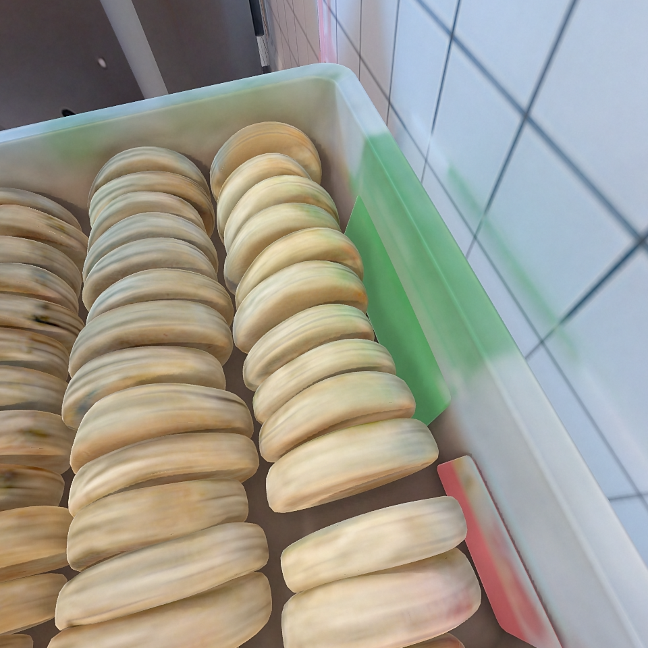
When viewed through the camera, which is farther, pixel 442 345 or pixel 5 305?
pixel 5 305

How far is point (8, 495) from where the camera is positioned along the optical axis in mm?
192

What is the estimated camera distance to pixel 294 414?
187mm

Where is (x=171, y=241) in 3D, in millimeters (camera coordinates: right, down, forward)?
(-100, -54, 250)

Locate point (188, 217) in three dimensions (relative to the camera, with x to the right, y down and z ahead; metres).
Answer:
(-0.099, -0.078, 0.278)

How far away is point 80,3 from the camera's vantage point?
682mm

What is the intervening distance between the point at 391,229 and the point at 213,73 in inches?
48.56

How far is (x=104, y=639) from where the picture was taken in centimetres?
14.3

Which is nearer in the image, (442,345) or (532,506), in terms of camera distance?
(532,506)

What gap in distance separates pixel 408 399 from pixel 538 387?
0.06m

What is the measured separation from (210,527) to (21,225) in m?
0.25

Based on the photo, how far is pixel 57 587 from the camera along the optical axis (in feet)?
0.62

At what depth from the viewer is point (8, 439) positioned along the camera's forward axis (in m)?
0.20

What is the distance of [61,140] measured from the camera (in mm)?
284

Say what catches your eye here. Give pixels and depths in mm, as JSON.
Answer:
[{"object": "pinkish-red flat strip", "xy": [511, 583], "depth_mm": 183}]

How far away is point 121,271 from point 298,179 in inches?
5.12

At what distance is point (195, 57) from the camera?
1.13 m

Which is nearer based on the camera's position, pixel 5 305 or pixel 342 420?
pixel 342 420
